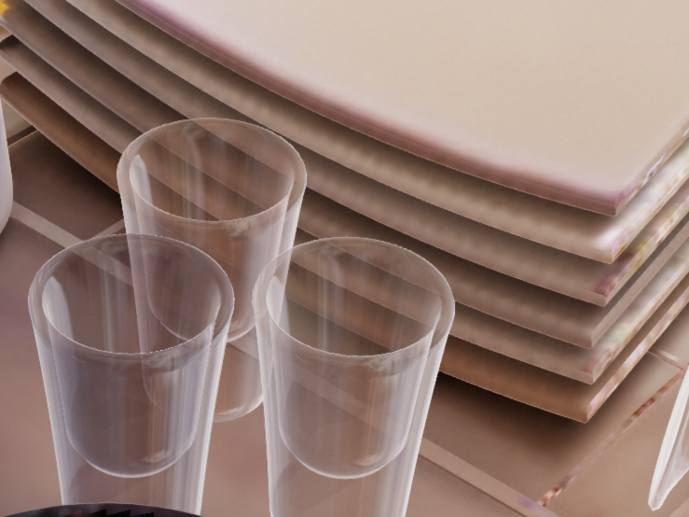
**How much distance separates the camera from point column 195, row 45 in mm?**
420 mm

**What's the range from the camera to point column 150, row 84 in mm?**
437 mm

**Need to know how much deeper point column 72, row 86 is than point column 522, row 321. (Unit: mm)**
63 mm

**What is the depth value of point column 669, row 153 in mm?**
386 mm

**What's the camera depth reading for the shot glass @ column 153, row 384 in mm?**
351 mm

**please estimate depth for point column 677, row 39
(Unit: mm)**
417 mm

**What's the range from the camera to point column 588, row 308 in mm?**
393 mm

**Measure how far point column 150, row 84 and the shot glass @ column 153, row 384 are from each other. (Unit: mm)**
103 mm

